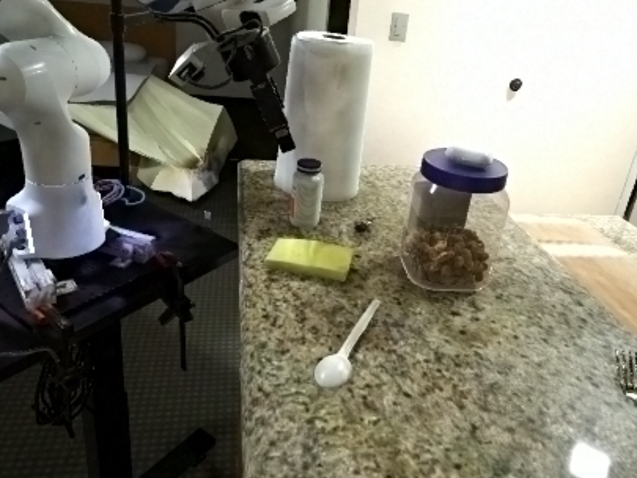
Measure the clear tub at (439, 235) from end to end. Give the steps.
Actual span ≈ 13.4 cm
Endpoints: (402, 225), (499, 246)
Apparent span = √((499 − 402)² + (246 − 225)²) = 99 px
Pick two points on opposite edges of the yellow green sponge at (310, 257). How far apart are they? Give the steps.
Actual span ≈ 11.2 cm
Endpoints: (270, 250), (348, 265)
Apparent span = √((348 − 270)² + (265 − 250)²) = 79 px
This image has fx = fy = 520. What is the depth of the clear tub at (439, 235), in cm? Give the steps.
Depth = focal length × actual span / apparent span = 520 × 13.4 / 99 = 70.4 cm
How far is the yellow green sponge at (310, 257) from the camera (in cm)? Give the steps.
Depth = focal length × actual span / apparent span = 520 × 11.2 / 79 = 73.7 cm
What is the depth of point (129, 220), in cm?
125.6
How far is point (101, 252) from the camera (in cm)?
108.7
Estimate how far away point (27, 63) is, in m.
0.80
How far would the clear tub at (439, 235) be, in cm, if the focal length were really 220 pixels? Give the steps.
Depth = focal length × actual span / apparent span = 220 × 13.4 / 99 = 29.8 cm
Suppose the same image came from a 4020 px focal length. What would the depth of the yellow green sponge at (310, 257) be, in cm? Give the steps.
Depth = focal length × actual span / apparent span = 4020 × 11.2 / 79 = 569.9 cm
